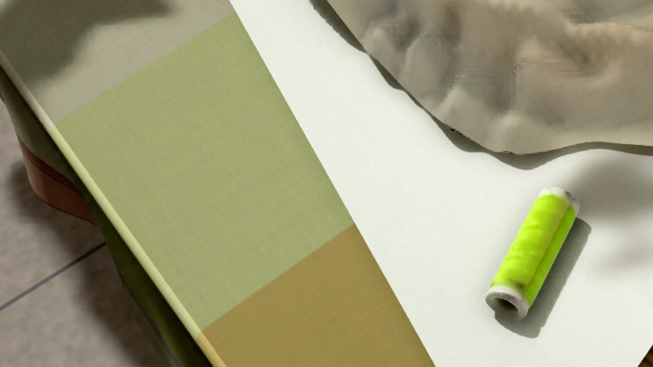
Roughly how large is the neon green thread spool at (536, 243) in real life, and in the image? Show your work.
Physical size ~ 6.7 cm
Edge pixels: (500, 315), (564, 190)
Size in the image = sqrt((564 - 500)**2 + (315 - 190)**2) = 140 px
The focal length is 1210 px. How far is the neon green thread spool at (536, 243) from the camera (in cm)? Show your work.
Distance from the camera = focal length * physical size / size in the image = 1210 * 6.7 / 140 = 57.9 cm
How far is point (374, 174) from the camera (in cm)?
62.3
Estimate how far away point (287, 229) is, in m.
0.613
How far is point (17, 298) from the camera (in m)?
1.536
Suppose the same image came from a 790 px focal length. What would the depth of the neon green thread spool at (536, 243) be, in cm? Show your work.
Distance from the camera = focal length * physical size / size in the image = 790 * 6.7 / 140 = 37.8 cm
